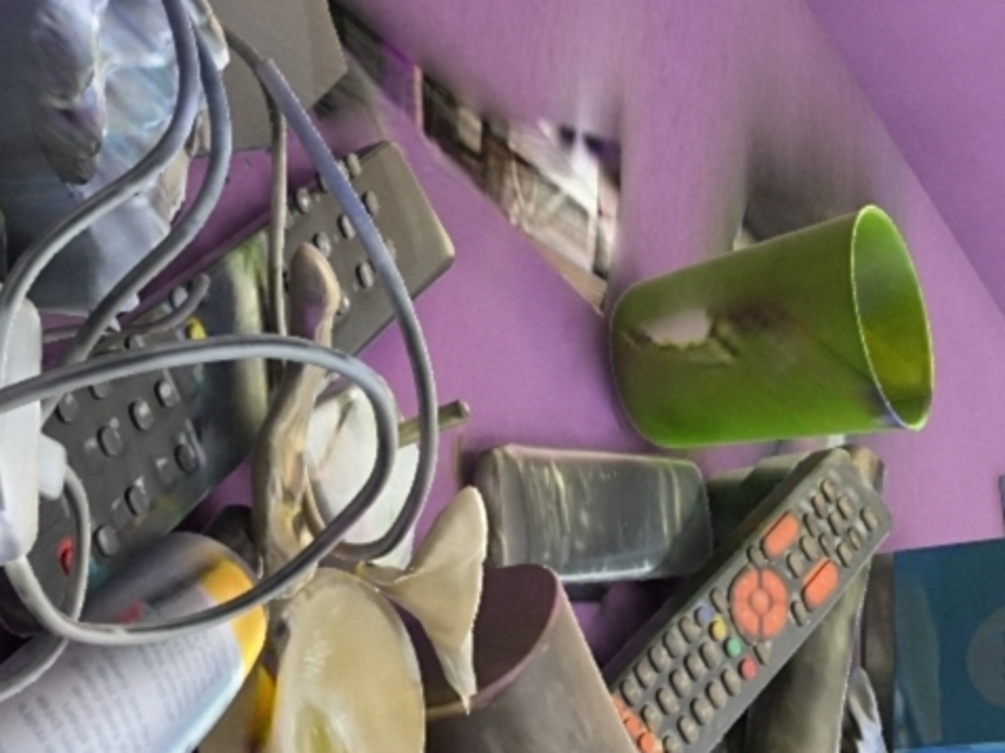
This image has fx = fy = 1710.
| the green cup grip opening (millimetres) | 66 |
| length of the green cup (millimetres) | 111 |
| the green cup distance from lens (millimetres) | 536 |
